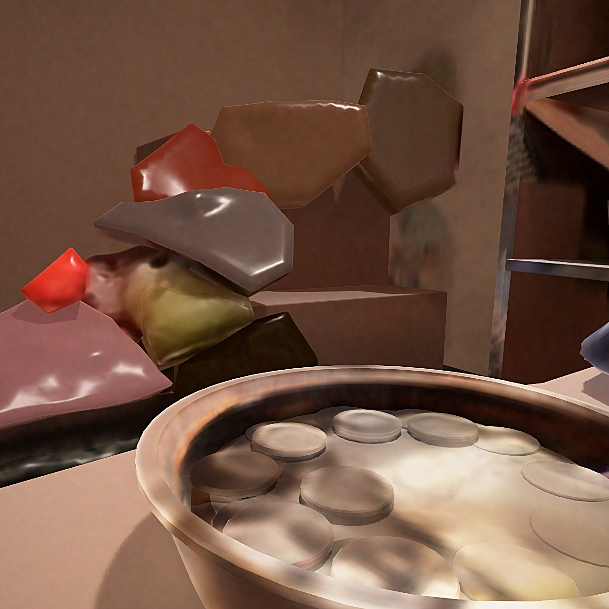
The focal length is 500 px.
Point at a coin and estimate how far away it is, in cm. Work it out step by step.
Location: (339, 490)
Endpoints: (300, 492), (394, 492)
Size in the image = 394 - 300 = 94 px
Actual size ~ 2.4 cm
Distance = focal length * actual size / size in the image = 500 * 2.4 / 94 = 12.8 cm
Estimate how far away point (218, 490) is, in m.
0.129
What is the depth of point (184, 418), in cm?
15.7
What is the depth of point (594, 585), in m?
0.100
